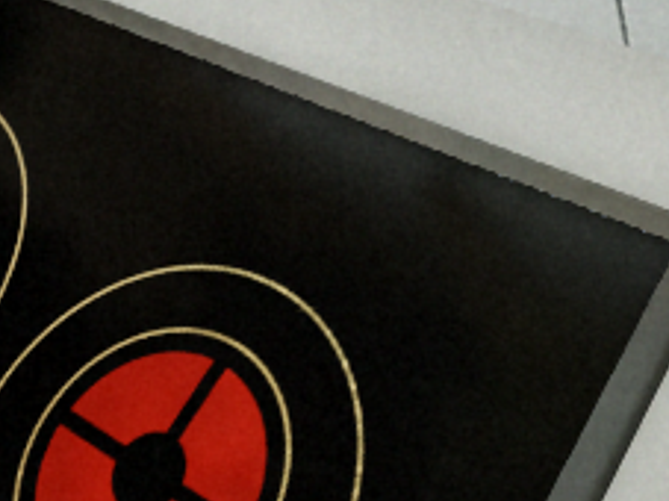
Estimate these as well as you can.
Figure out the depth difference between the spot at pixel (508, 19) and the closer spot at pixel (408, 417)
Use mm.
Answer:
approximately 36 millimeters
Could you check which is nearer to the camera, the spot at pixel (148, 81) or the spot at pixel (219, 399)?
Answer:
the spot at pixel (219, 399)
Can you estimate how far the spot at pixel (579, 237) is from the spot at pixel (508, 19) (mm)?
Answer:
approximately 62 millimeters
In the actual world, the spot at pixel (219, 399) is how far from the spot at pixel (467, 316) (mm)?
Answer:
approximately 54 millimeters
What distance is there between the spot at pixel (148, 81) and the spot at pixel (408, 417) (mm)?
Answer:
approximately 115 millimeters
